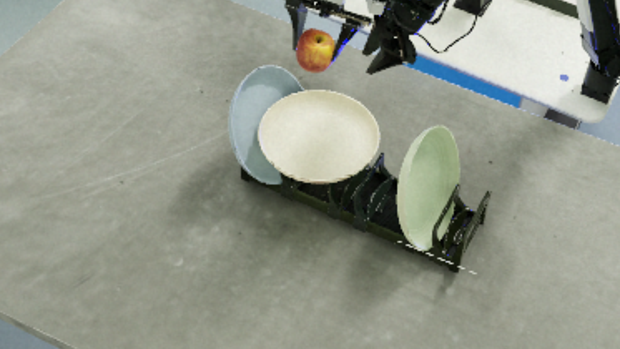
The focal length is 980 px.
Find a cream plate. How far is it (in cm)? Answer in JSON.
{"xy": [338, 135], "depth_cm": 163.0}
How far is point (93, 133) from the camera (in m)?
1.692
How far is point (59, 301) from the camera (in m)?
1.455
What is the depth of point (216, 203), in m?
1.610
